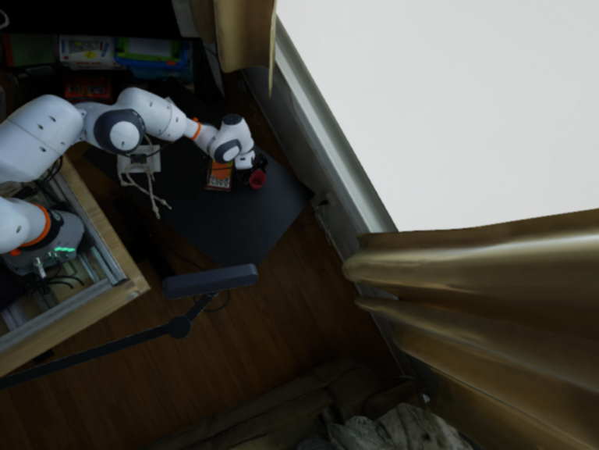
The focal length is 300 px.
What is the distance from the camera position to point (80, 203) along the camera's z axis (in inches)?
39.39

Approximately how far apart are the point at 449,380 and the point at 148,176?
1442 mm

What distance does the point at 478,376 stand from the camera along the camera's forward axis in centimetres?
71.4

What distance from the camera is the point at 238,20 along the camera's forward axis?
982 millimetres

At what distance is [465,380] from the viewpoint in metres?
0.791

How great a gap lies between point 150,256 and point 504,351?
1.613 m

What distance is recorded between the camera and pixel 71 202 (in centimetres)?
98.0

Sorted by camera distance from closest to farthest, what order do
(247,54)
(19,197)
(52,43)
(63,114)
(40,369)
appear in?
(40,369) < (63,114) < (19,197) < (247,54) < (52,43)

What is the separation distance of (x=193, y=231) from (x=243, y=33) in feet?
2.630

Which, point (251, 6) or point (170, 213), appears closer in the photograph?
point (251, 6)

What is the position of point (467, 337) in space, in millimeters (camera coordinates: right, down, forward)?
(317, 211, 562)

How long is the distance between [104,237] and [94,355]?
1.680 feet

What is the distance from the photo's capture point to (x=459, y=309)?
0.835m

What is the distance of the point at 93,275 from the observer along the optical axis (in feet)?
3.085

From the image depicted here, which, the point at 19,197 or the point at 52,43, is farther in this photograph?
the point at 52,43

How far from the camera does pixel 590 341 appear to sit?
15.15 inches

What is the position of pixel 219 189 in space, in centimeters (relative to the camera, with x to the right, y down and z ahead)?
(-36.4, -16.1, 135.4)

